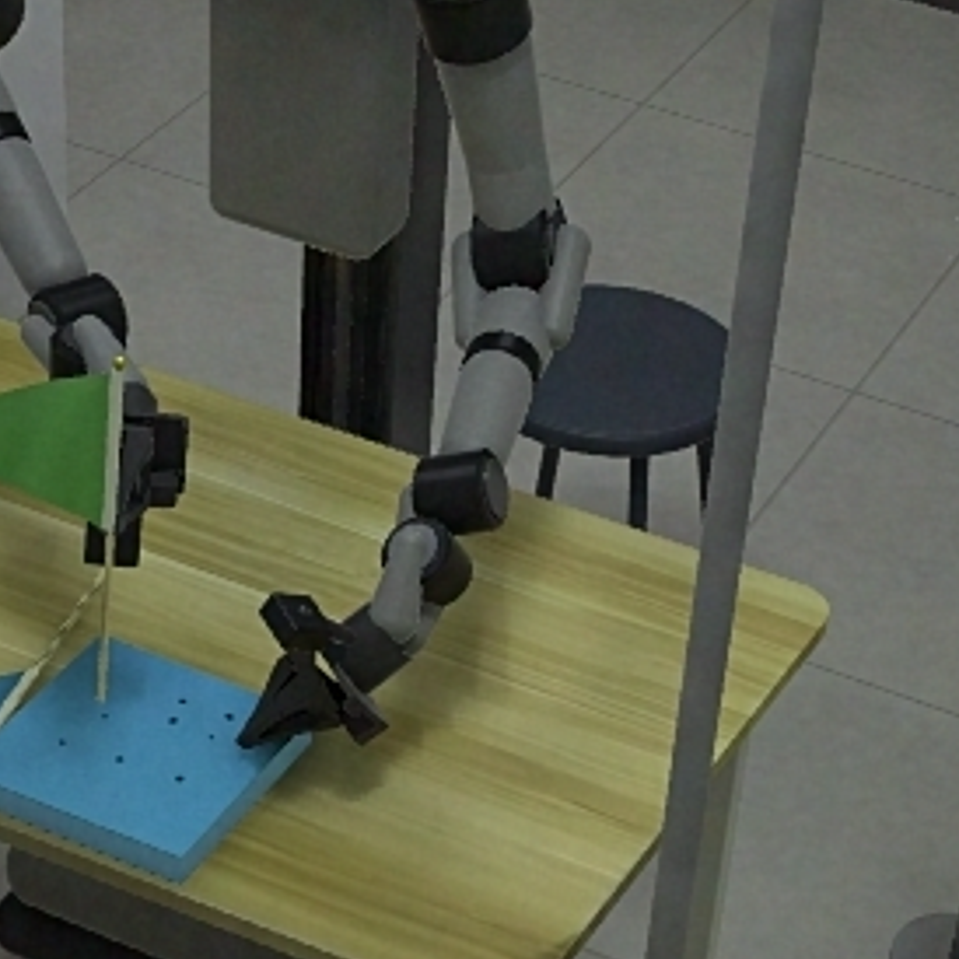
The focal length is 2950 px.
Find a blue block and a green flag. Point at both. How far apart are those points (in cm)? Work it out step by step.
Blue block: at (180, 754), depth ~ 226.6 cm
Green flag: at (71, 467), depth ~ 206.7 cm
Gap in the image plane ~ 20.8 cm
Depth gap = 226.6 - 206.7 = 19.9 cm
Total distance = sqrt(gap in the image plane**2 + depth gap**2) = sqrt(20.8**2 + 19.9**2) = 28.8 cm
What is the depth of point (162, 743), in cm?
227.5
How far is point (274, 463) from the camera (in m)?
2.615
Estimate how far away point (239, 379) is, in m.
4.051
